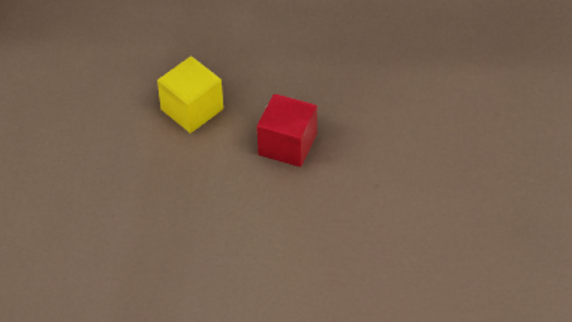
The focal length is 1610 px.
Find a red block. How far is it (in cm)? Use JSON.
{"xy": [297, 120], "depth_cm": 165.3}
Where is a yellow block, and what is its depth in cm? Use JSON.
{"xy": [196, 92], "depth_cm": 169.1}
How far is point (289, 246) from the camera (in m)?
1.615
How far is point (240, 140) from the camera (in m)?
1.708
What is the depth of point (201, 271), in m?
1.608
